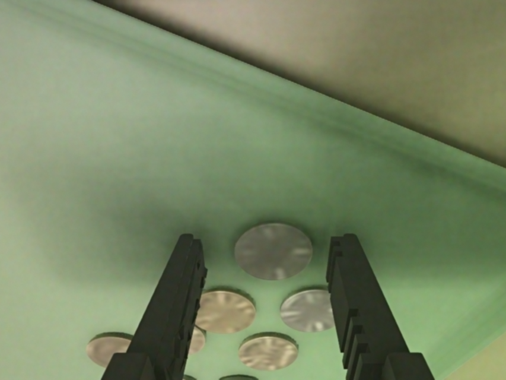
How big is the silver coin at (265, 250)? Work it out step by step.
Actual span ~ 2.4 cm
Edge pixels: (234, 250), (312, 250)
Span in the image = 312 - 234 = 78 px
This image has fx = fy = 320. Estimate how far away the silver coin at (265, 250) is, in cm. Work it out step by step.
Distance from the camera = focal length * actual span / span in the image = 320 * 2.4 / 78 = 9.8 cm
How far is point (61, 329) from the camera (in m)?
0.123
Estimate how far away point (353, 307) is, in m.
0.070
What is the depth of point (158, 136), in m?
0.081
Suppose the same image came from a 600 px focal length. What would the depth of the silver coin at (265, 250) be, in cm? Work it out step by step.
Distance from the camera = focal length * actual span / span in the image = 600 * 2.4 / 78 = 18.5 cm
